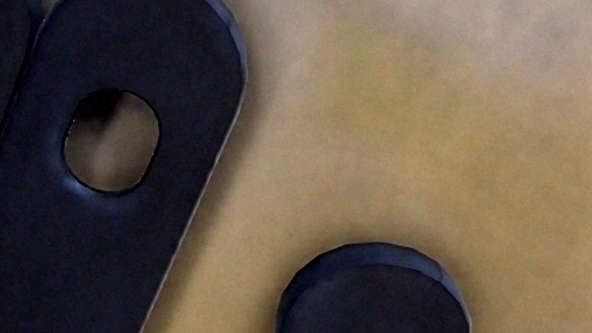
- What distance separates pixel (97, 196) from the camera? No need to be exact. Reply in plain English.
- Measured from the camera, pixel (97, 196) is 10 cm away.
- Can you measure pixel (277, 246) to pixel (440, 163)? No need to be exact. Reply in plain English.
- The actual distance between pixel (277, 246) and pixel (440, 163) is close to 2 cm.
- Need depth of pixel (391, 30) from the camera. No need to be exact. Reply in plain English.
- Along the camera's viewing axis, pixel (391, 30) is 10 cm out.
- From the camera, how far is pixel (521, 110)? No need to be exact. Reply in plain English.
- In camera coordinates, pixel (521, 110) has a depth of 10 cm.
